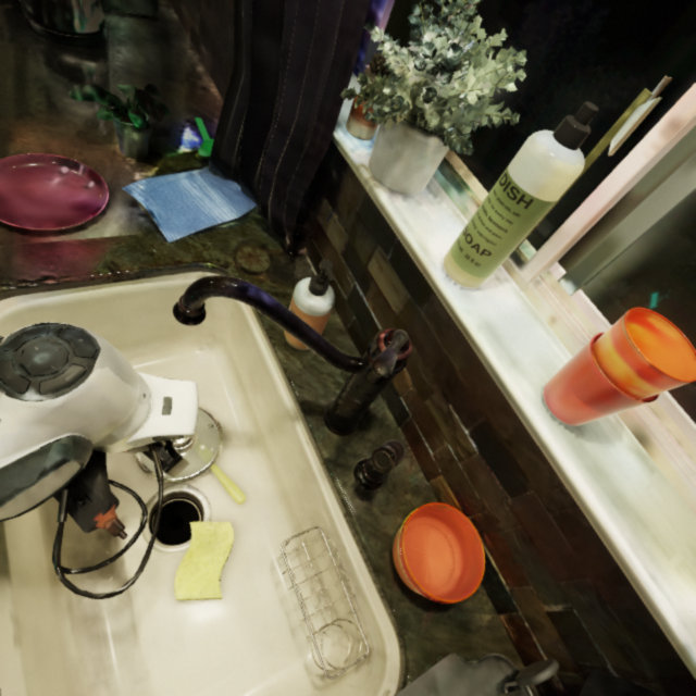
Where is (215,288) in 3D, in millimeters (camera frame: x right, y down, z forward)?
(-133, -59, 422)

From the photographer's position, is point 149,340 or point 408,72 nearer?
point 408,72

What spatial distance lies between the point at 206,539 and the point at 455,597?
0.41 m

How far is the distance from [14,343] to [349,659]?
0.64 m

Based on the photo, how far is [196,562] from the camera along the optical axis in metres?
0.69

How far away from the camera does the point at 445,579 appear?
0.58 m

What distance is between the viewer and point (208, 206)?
833 mm

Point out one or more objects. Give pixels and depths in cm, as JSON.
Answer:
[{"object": "orange bowl", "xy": [438, 572], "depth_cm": 58.0}, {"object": "faucet lever", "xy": [397, 350], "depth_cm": 42.3}, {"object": "silver wire sink caddy", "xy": [334, 557], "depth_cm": 63.6}, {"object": "potted plant", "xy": [436, 78], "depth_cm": 44.7}, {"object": "faucet spout", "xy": [196, 294], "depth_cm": 42.9}, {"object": "green dish soap bottle", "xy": [522, 178], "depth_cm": 40.6}]

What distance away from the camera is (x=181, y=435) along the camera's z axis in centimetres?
46.5

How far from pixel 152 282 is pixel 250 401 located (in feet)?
0.94

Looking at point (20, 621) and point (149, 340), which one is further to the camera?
point (149, 340)

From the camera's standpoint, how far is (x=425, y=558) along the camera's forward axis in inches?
23.02

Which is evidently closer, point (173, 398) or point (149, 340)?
point (173, 398)

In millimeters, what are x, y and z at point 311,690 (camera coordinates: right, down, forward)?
(-55, 517, 635)

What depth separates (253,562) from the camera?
2.383ft

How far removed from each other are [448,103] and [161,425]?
1.609ft

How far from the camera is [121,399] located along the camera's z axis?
375 millimetres

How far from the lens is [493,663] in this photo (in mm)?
534
